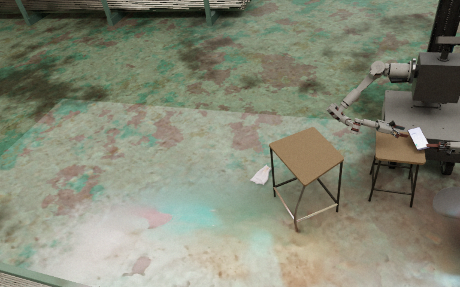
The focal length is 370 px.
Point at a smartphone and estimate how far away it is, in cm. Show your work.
Pixel: (417, 140)
Endpoints: (413, 127), (424, 149)
Apparent size = √((424 − 413)² + (149 − 127)²) = 25 px
Real size ≈ 16.4 cm
Depth = focal length × real size / apparent size = 370 × 16.4 / 25 = 242.7 cm
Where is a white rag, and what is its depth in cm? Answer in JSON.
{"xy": [262, 179], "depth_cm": 289.2}
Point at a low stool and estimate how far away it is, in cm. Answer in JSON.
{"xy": [398, 154], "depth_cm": 233.3}
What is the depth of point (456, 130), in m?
2.485
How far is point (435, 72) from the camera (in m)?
2.299
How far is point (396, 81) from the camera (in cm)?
244.2
